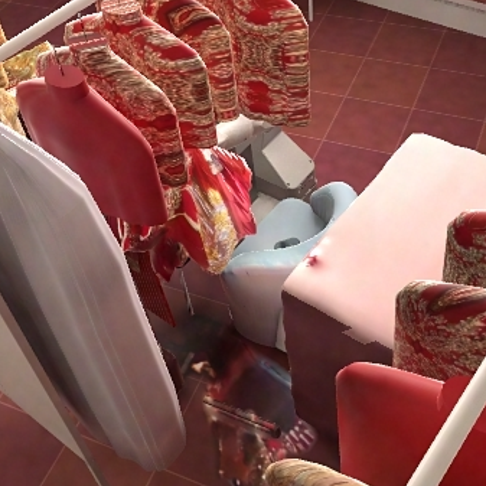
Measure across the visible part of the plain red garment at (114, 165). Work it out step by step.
Real size ≈ 45.1 cm
Edges: (31, 79), (167, 220)
Size in pixels = √((167 - 31)² + (220 - 79)²) = 196 px
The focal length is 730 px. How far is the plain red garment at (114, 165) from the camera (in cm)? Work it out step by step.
Distance from the camera = focal length · real size / size in pixels = 730 · 45.1 / 196 = 168.0 cm
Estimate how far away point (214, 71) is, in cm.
193.4
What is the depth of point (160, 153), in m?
1.76
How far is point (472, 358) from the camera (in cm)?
115.1
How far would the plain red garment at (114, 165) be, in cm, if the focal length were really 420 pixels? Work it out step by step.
Distance from the camera = focal length · real size / size in pixels = 420 · 45.1 / 196 = 96.6 cm
